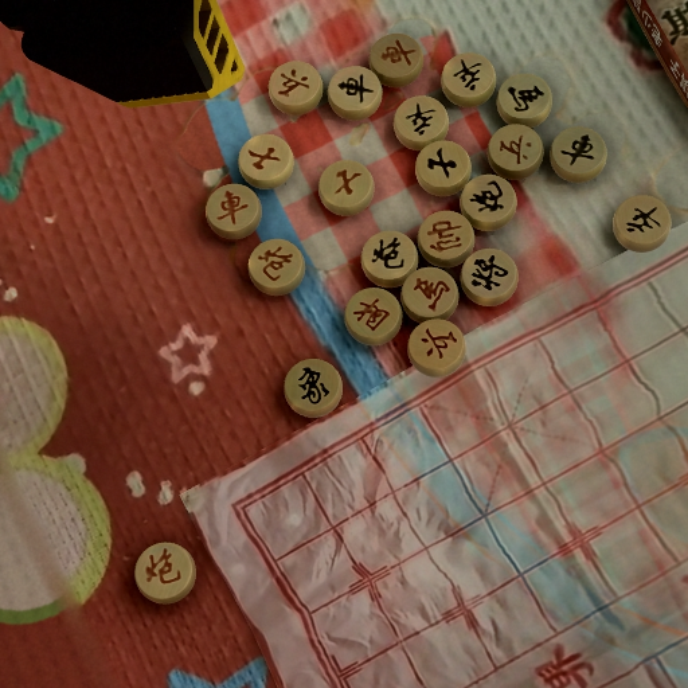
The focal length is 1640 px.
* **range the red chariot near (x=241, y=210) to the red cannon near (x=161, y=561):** 0.172 metres.
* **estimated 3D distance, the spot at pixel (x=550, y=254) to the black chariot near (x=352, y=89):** 0.127 metres.
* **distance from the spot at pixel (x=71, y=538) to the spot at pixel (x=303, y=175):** 0.205 metres.
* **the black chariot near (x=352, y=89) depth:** 0.792 metres.
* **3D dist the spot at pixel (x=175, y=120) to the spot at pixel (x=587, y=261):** 0.215 metres.
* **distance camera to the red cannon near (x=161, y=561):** 0.712 metres.
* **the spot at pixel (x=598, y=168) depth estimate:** 0.766 metres.
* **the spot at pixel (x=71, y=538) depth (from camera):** 0.731 metres.
